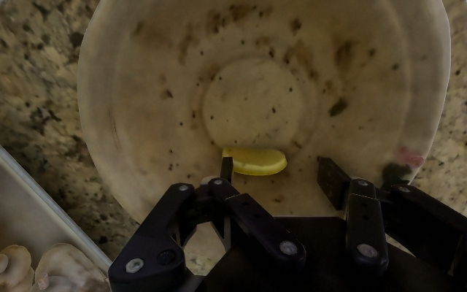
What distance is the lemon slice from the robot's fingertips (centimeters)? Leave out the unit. 0.6
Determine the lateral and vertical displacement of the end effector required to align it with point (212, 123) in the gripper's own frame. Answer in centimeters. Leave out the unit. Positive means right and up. [-4.9, 3.0]
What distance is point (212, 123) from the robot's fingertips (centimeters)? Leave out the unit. 6.0
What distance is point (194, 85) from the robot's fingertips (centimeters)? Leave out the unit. 8.9
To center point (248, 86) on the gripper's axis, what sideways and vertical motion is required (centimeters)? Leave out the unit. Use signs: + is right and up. [-2.0, 6.0]
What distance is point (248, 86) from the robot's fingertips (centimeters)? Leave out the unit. 6.6
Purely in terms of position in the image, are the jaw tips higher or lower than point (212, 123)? lower
